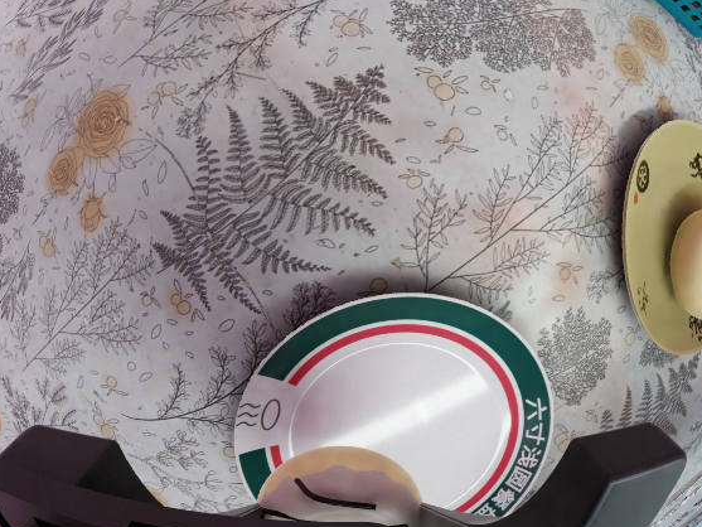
Any idea how far the beige donut at (701, 235) is from the point at (644, 197)? [m] 0.043 m.
Distance of the point at (80, 8) from camera < 0.08 m? Nope.
What's the depth of the beige donut at (701, 235) in this frame? [m] 0.154 m.
How much distance separates the camera from the point at (383, 249)? [m] 0.188 m.
Depth to the point at (627, 225), please. [m] 0.169 m.
The point at (627, 225) and the point at (383, 249): distance? [m] 0.139 m.
the depth at the point at (495, 503)? [m] 0.190 m.
